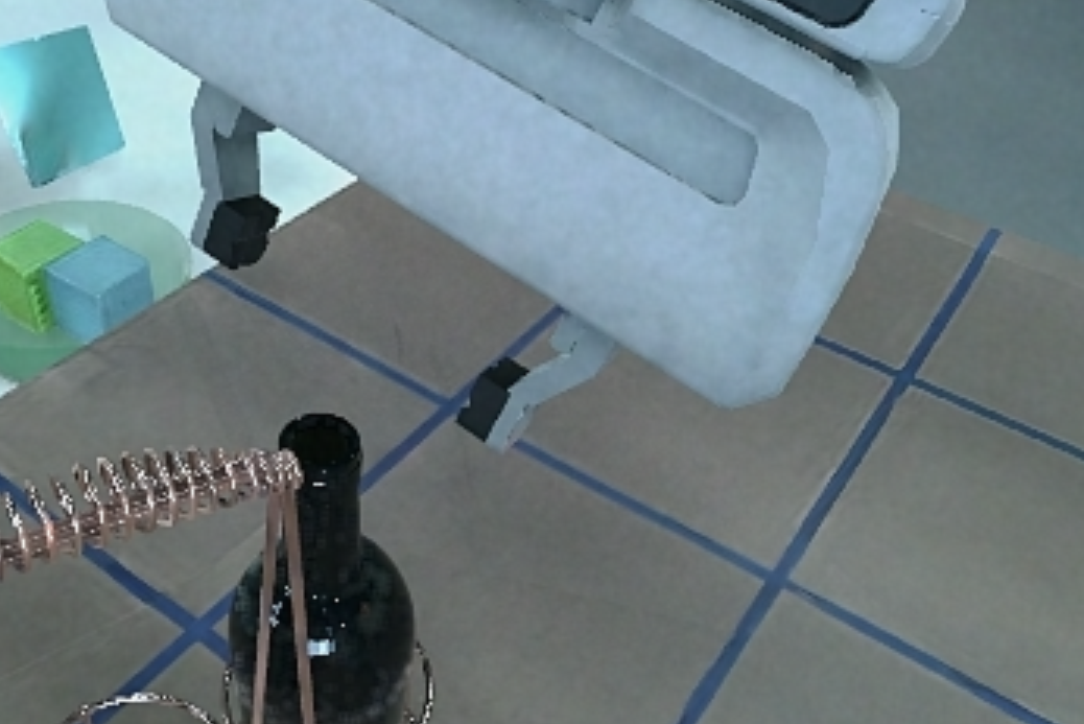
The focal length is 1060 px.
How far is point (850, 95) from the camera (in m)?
0.197
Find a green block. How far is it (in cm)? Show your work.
Pixel: (14, 264)
Edges: (8, 316), (41, 219)
Size in pixels = sqrt((41 - 8)^2 + (316 - 219)^2) = 102 px
Physical size: about 8.6 cm
Distance from the camera = focal length * physical size / size in pixels = 1060 * 8.6 / 102 = 89.4 cm
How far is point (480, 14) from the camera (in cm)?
23.3
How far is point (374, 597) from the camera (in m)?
0.382
